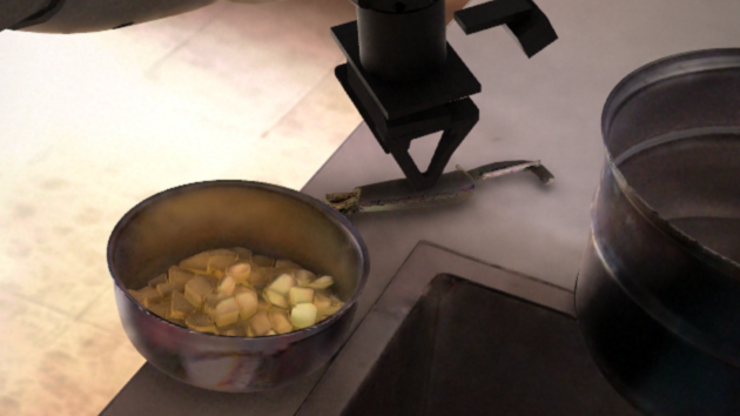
Input: How far is the spot at (323, 267) to the potato chunk located at (229, 313) in centimetres? Number only.
Output: 8.7
Input: distance from camera to the spot at (323, 267) in centimetres? Number only.
Output: 88.6
Input: is the utensil located at (399, 190) nearer to camera compared to the potato chunk located at (229, 313)
Output: No.
